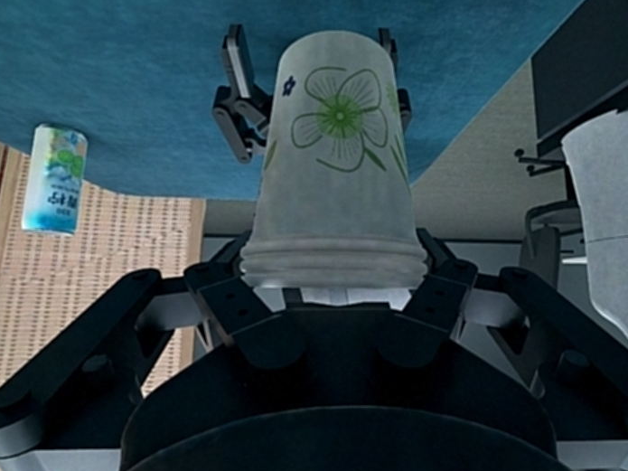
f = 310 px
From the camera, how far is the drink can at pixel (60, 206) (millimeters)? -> 445
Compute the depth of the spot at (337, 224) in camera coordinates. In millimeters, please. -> 93
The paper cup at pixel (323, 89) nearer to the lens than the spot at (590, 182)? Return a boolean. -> true
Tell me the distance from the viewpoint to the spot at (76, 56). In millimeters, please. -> 320
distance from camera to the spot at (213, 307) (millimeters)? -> 80
